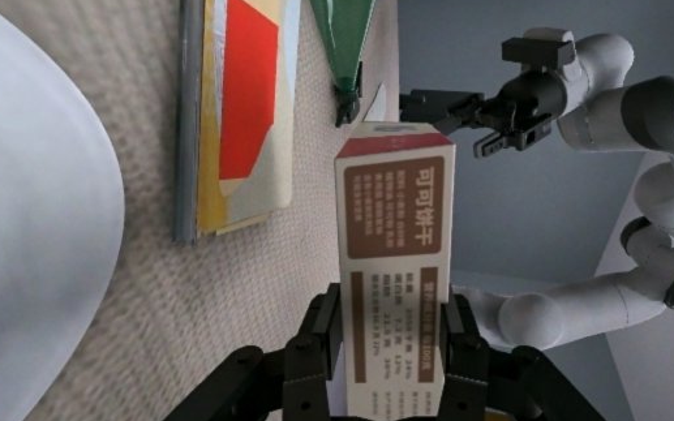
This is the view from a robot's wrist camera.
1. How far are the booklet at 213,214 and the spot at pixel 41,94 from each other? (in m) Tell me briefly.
Just about 0.122 meters.
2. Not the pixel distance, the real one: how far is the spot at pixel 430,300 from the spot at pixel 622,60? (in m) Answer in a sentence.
The distance is about 0.538 meters.
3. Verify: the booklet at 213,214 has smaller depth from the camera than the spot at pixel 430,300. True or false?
False
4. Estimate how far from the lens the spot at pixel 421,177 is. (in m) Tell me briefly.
Roughly 0.130 meters.
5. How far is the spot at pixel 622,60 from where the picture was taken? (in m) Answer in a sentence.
The spot at pixel 622,60 sits about 0.430 meters away.
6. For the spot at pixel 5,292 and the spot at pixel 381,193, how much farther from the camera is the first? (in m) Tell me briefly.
Something like 0.025 meters.
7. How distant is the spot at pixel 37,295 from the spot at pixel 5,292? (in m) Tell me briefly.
Just about 0.009 meters.
